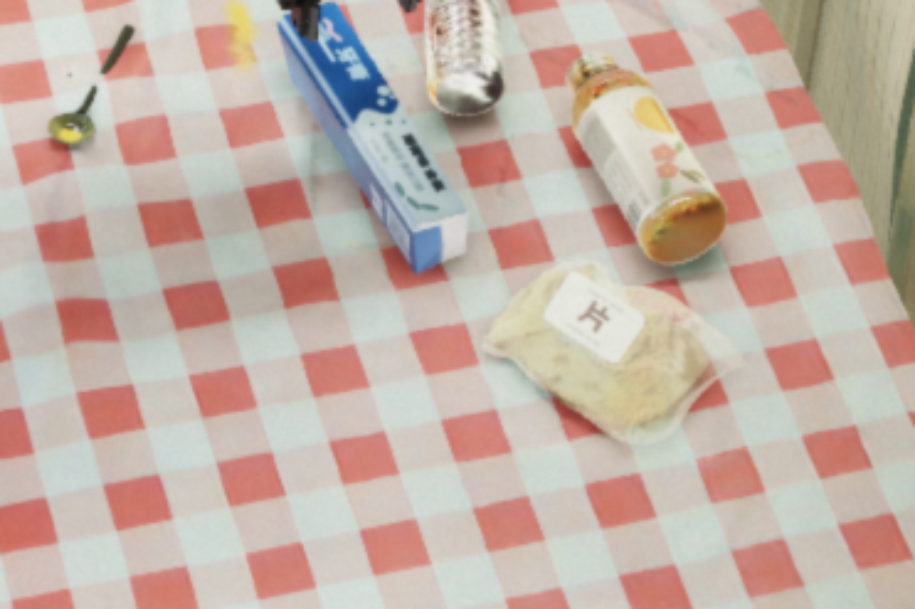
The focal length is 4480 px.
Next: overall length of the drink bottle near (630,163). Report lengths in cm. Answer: 15
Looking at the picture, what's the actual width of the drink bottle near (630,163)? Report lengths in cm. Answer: 6
